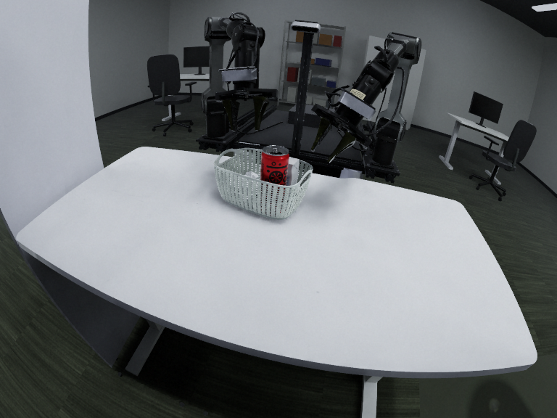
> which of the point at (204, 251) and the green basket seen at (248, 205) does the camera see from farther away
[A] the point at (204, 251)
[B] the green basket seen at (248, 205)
B
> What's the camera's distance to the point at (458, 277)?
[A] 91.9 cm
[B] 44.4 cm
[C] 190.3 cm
B
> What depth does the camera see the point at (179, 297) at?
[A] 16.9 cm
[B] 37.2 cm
B
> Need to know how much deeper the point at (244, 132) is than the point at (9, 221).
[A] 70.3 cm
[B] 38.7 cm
A
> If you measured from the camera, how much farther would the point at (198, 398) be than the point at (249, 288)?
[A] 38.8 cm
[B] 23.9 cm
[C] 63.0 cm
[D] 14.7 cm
A
